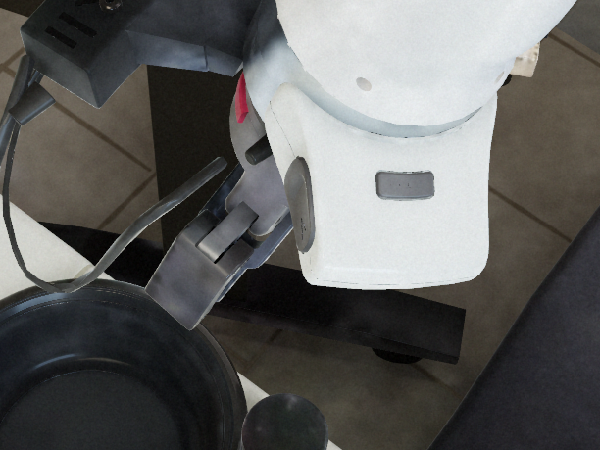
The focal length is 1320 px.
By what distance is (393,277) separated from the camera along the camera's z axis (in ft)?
1.471

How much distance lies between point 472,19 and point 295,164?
0.097 metres

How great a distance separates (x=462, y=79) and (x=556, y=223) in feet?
5.124

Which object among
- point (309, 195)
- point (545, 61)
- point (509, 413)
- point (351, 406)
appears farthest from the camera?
point (545, 61)

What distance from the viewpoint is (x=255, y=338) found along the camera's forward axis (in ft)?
5.989

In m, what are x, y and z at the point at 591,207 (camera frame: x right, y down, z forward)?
(0.434, -0.026, 1.964)

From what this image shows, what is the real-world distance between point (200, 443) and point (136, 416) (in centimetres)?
4.2

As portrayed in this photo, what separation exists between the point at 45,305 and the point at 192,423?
0.108 m

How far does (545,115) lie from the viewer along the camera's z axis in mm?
2045

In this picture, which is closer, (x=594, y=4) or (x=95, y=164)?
(x=95, y=164)

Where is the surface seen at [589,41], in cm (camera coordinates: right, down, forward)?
(46.6, -29.5, 212.5)

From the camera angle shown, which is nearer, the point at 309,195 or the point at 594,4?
the point at 309,195

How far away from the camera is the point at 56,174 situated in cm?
194.3

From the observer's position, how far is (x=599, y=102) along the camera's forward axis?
81.24 inches

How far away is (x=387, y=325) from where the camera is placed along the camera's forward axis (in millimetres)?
1707

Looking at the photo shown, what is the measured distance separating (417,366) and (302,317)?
209mm

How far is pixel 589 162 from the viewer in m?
2.005

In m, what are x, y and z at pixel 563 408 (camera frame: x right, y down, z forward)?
(0.266, 0.185, 1.333)

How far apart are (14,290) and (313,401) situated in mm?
1016

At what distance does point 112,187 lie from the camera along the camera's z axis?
1.936 metres

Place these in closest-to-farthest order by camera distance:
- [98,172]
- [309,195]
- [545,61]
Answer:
[309,195], [98,172], [545,61]

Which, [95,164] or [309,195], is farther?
[95,164]

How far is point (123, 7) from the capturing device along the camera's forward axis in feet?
1.555
